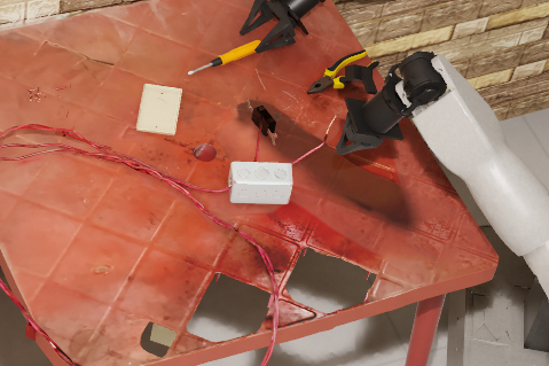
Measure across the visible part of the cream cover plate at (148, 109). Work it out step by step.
Real size: about 7.2 cm
Edges: (139, 106), (178, 112)
Size in pixels = sqrt((178 - 139)^2 + (112 - 106)^2) = 39 px
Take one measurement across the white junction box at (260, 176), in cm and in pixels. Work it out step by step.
Real size: about 7.5 cm
Edges: (260, 162), (260, 203)
Size in pixels = 203 - 162 = 41 px
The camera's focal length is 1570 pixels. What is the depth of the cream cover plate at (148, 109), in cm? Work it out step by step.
Depth = focal length * real size / size in pixels = 1570 * 7.2 / 39 = 289.8 cm
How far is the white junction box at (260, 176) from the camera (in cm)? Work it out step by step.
Depth = focal length * real size / size in pixels = 1570 * 7.5 / 41 = 287.2 cm
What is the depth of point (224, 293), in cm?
354.4
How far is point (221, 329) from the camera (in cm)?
347.6
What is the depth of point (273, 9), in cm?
298.5
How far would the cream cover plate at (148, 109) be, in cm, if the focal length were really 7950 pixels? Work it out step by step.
Depth = focal length * real size / size in pixels = 7950 * 7.2 / 39 = 1467.7 cm
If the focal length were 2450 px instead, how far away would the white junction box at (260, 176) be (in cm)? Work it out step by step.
Depth = focal length * real size / size in pixels = 2450 * 7.5 / 41 = 448.2 cm
